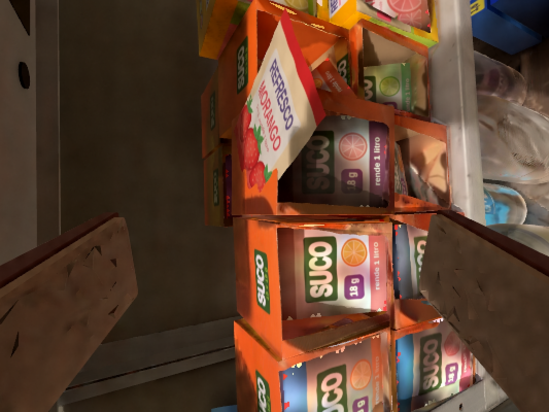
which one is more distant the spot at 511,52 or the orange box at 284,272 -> Farther: the spot at 511,52
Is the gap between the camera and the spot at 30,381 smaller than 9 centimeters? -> Yes
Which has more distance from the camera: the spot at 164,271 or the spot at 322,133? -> The spot at 164,271 is deeper.
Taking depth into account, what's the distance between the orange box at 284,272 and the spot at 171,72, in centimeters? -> Estimated: 39.2 centimeters.
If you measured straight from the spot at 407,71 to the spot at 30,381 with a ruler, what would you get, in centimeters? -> Just about 38.1 centimeters.
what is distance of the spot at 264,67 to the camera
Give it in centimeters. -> Approximately 19.1 centimeters.
